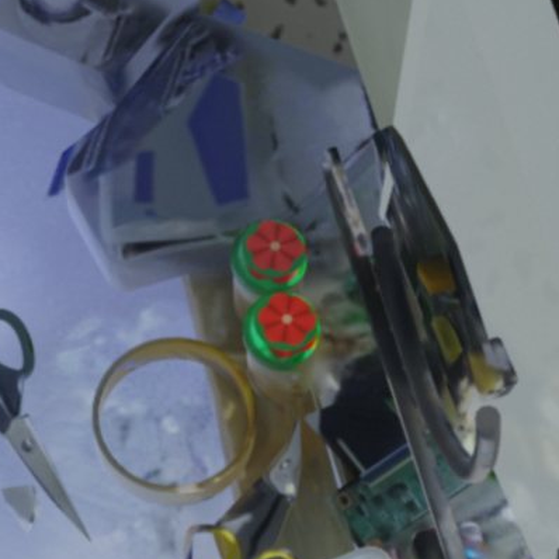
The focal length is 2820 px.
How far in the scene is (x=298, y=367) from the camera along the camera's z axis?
4.697ft

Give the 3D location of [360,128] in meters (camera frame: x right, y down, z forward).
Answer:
(0.043, -0.080, 1.491)

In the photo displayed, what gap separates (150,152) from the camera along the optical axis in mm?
1484

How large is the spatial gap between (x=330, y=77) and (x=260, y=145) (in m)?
0.054

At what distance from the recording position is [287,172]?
4.859 feet

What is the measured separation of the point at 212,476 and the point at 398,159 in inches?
7.47

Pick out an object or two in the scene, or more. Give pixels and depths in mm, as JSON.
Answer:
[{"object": "box", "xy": [69, 48], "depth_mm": 1472}, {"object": "yellow lined tape roll", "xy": [177, 350], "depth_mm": 1484}, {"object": "yellow handled scissors", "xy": [257, 540], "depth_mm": 1446}]

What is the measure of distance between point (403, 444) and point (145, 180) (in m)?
0.193

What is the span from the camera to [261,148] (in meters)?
1.486

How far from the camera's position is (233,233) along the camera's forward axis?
4.844 ft

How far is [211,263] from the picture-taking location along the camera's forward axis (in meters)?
1.507

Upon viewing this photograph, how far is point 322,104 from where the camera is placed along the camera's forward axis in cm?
149.6

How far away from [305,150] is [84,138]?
0.125 m

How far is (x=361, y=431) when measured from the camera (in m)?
1.467

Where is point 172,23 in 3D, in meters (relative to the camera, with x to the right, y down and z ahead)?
(-0.057, -0.136, 1.495)
